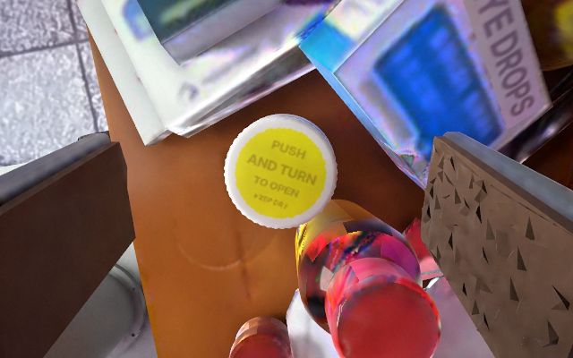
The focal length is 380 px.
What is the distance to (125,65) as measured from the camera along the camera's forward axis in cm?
17.2

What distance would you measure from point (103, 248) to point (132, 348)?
761 mm

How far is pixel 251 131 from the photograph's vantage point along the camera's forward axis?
0.122 metres

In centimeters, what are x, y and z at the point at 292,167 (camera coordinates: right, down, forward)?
(0.2, -0.4, 12.3)

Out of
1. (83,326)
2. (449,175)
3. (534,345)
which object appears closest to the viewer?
(534,345)

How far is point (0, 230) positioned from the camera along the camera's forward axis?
0.049m

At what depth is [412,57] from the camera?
0.123m

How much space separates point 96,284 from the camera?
7.3 centimetres

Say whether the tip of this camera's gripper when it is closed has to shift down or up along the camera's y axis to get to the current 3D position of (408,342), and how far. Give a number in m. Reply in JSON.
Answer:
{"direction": "down", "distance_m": 0.040}

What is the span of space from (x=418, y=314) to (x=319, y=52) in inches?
3.42

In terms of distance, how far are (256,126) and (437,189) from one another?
6.2 cm

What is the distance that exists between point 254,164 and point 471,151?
6.9cm

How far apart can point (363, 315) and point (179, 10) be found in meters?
0.106

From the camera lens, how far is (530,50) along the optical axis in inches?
5.44

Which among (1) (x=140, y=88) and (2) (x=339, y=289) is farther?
(1) (x=140, y=88)

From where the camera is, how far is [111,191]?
79 millimetres

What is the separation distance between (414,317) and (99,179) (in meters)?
0.082

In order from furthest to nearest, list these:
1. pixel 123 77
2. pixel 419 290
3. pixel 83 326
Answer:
pixel 83 326
pixel 123 77
pixel 419 290

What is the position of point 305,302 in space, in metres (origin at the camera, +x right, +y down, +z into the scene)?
(0.006, 0.041, 0.127)

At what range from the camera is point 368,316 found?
0.323ft

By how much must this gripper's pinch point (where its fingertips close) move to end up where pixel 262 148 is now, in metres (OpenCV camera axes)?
(-0.005, -0.012, 0.034)

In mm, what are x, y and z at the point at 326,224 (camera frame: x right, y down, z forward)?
(15, 17, 139)

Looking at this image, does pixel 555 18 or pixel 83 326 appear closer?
pixel 555 18

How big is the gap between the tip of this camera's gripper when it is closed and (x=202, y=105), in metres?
0.070

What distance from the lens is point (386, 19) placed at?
11.3cm

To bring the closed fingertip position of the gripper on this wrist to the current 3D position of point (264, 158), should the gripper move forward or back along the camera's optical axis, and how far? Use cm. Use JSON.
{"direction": "forward", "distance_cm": 3.5}

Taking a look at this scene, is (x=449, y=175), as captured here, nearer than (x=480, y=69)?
Yes
